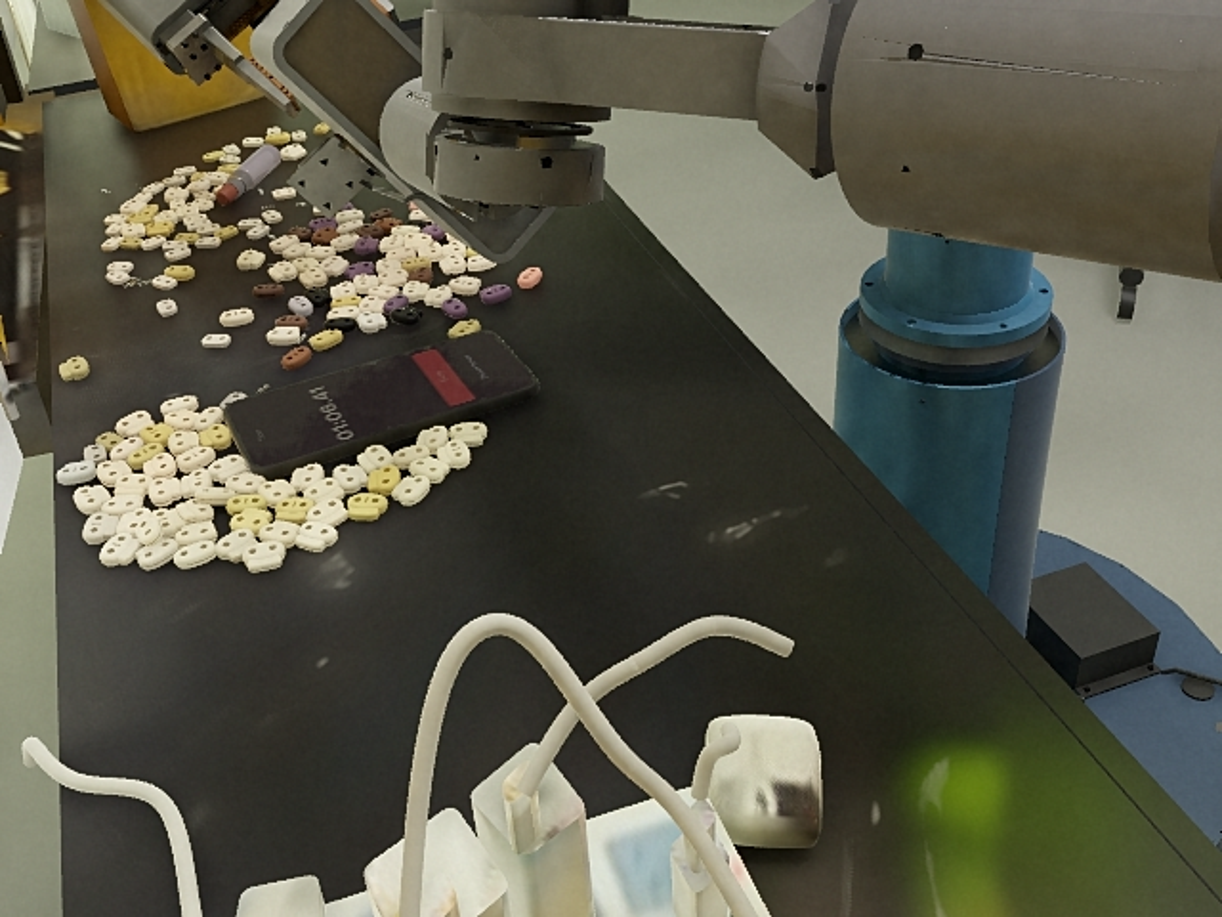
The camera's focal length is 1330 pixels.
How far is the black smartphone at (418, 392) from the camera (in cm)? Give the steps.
True size ≈ 16.2 cm
Edge pixels: (236, 445), (523, 363)
Size in pixels = √((523 - 236)² + (445 - 363)²) = 298 px
Distance = focal length × true size / size in pixels = 1330 × 16.2 / 298 = 72.3 cm
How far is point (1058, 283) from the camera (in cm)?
233.0
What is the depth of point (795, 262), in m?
2.447
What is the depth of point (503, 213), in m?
0.488
